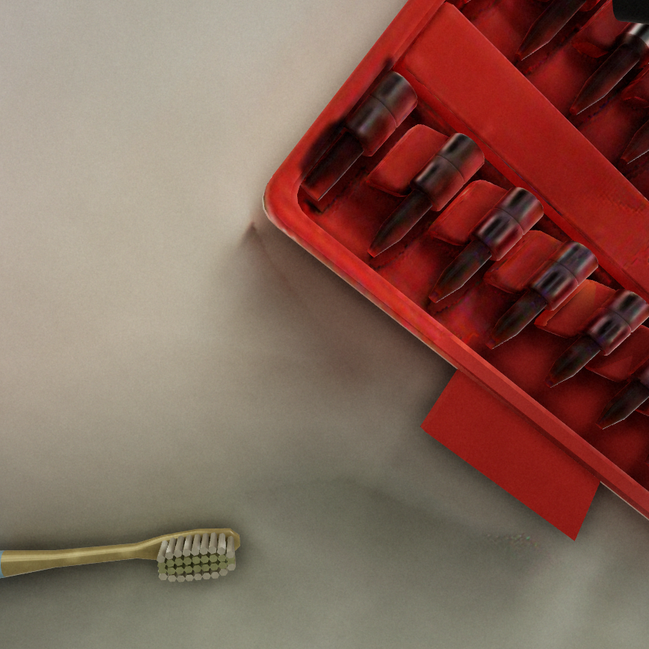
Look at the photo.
| closest to lens, point [540, 223] or the bit socket near [392, 91] | the bit socket near [392, 91] |
| sensor-to-point [463, 257] distance | 6.3 in |
| Distance (the bit socket near [392, 91], point [504, 217]) | 1.8 in |
